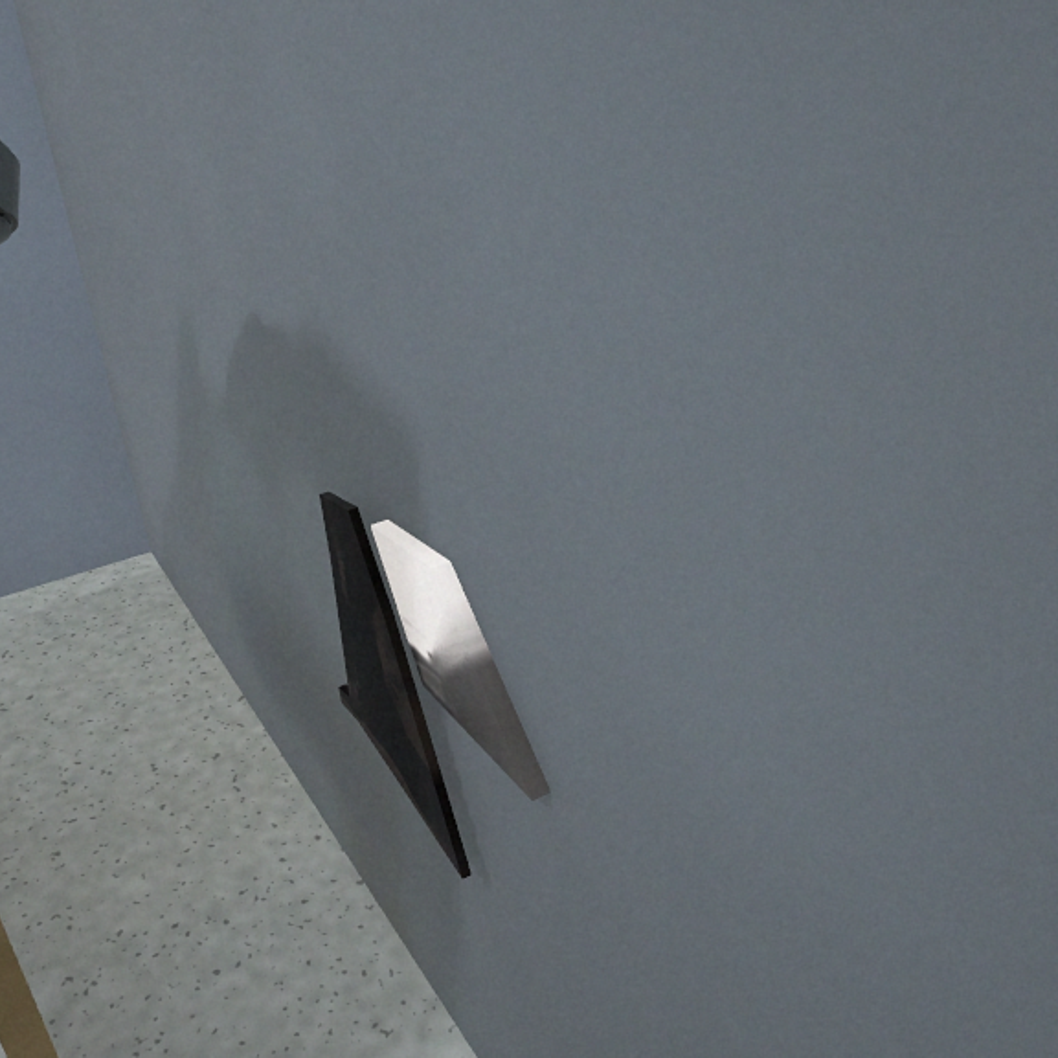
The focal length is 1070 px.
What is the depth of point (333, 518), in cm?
114.1
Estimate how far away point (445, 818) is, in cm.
112.5
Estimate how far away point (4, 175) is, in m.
0.89
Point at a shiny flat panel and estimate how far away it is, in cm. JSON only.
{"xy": [445, 641], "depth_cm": 101.0}
